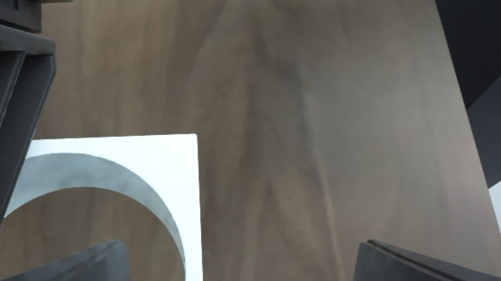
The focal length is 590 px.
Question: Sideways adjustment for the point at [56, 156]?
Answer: 4.8 centimeters to the left

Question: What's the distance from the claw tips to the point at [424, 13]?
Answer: 27.3 centimeters

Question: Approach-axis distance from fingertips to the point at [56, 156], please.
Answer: 4.9 centimeters

